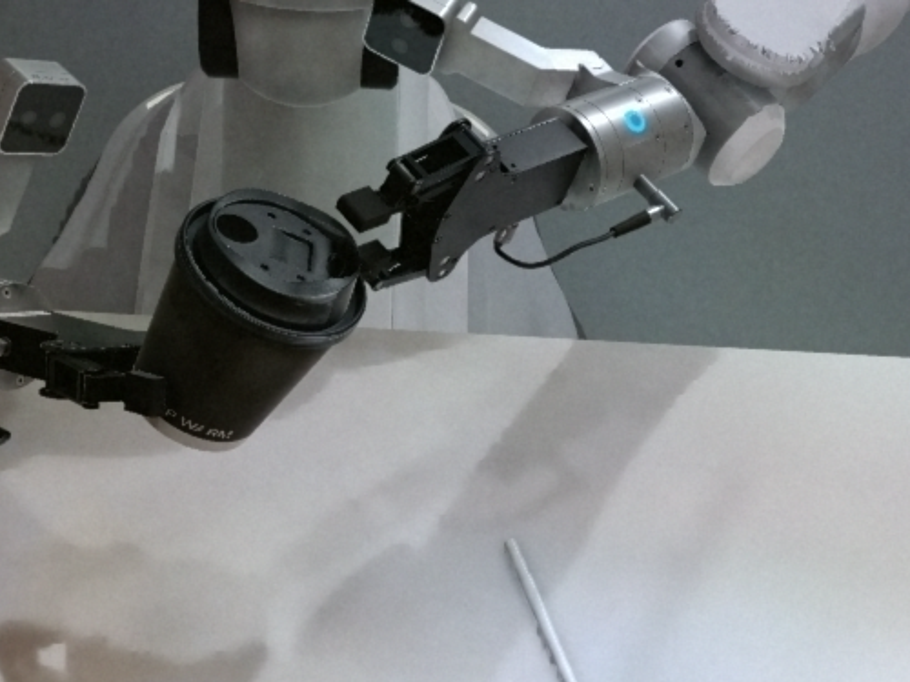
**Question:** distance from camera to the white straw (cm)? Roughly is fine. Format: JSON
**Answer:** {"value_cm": 97}

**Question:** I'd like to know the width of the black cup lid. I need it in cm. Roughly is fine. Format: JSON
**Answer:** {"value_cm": 9}

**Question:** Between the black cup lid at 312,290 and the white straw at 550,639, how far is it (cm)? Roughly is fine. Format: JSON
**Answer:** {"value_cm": 34}

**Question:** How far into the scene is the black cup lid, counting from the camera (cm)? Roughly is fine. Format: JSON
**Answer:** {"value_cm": 70}

